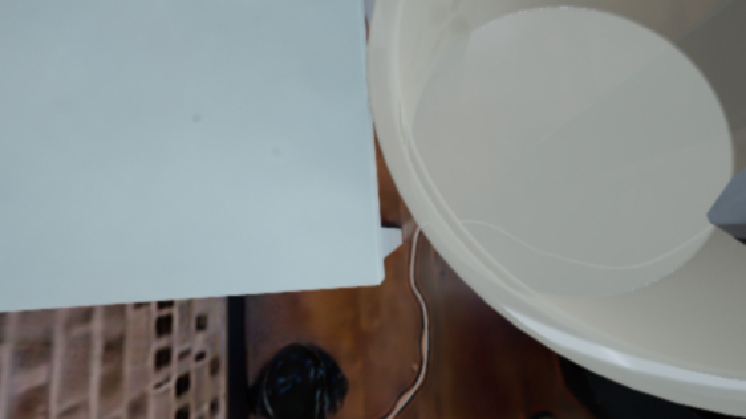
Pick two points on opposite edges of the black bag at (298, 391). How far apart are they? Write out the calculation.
Actual size ≈ 19.4 cm
Edges: (264, 380), (323, 399)
Size in the image = √((323 - 264)² + (399 - 380)²) = 62 px
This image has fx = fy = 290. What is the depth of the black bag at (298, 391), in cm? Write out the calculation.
Distance from the camera = focal length × actual size / size in the image = 290 × 19.4 / 62 = 90.7 cm
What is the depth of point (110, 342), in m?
0.59
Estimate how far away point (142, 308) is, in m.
0.66
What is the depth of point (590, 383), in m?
0.86
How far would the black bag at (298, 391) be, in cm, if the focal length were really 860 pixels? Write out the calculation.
Distance from the camera = focal length × actual size / size in the image = 860 × 19.4 / 62 = 269.1 cm
